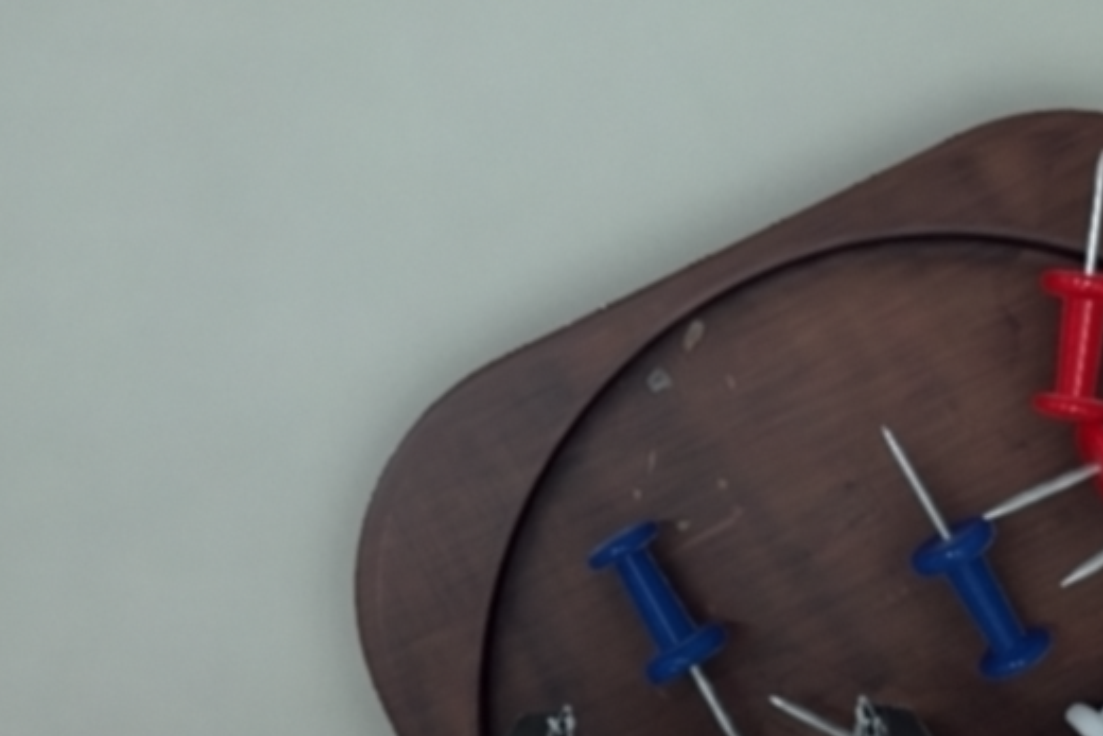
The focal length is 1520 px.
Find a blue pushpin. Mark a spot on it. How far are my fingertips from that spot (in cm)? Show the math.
Where the fingertips would meet: pixel (714, 725), depth: about 11.7 cm
Blue pushpin: pixel (1010, 639), depth: about 13.1 cm
Forward = object depth - fingertip depth = 13.1 - 11.7 = 1.4 cm
Right of the fingertips: about 2.6 cm
Down from the fingertips: about -0.3 cm
Total distance = sqrt(forward^2 + right^2 + down^2) = sqrt(1.4^2 + 2.6^2 + (-0.3)^2) = 3.0 cm
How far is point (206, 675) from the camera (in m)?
0.15
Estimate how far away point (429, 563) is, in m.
0.13
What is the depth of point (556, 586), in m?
0.14
